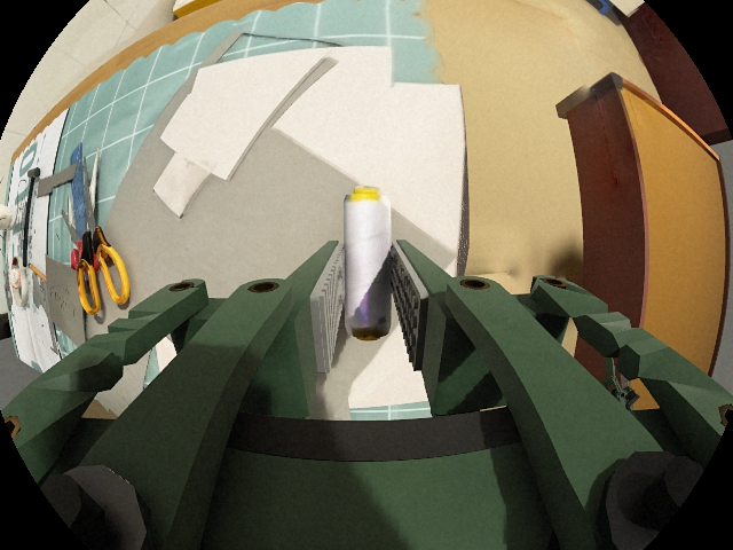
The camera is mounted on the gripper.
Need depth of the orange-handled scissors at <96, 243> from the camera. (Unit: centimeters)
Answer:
Roughly 15.9 centimeters
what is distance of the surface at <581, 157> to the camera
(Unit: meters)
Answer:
Roughly 0.854 meters
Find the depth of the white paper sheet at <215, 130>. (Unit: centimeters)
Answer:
Roughly 16.6 centimeters
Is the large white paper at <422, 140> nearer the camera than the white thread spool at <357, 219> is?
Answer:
No
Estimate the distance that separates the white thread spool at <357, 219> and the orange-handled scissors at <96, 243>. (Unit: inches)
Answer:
Roughly 9.9 inches
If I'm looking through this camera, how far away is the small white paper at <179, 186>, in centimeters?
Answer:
Roughly 16.9 centimeters
